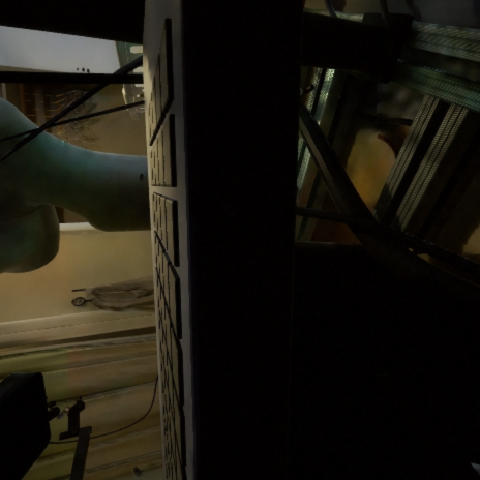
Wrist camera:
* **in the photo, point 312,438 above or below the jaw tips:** below
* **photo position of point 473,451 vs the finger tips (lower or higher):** lower
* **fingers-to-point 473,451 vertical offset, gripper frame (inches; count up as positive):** -2
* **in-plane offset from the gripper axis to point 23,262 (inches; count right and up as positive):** -12, -2
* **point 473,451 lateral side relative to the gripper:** right
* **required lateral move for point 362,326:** right
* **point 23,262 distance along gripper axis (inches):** 13
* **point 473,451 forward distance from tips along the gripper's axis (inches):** 1
